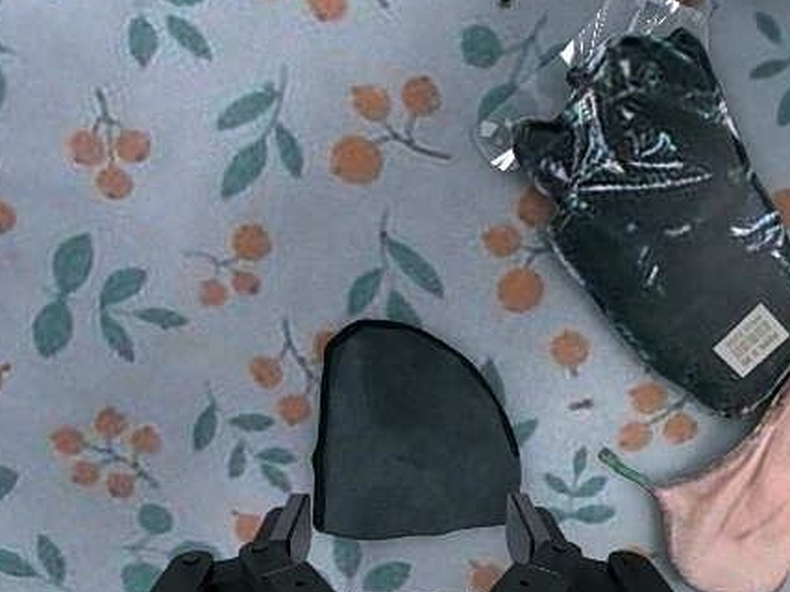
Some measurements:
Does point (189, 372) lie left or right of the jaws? left
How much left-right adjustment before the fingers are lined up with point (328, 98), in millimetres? left by 44 mm
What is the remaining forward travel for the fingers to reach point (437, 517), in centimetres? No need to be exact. 13 cm
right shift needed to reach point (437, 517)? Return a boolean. true
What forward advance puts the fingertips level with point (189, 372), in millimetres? 140 mm
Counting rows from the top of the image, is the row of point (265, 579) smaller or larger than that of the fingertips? larger
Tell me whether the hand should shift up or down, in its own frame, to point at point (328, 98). up
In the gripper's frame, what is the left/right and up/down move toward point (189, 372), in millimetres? left by 133 mm / up by 24 mm
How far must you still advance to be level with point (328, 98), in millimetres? 140 mm
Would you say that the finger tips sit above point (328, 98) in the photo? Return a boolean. false
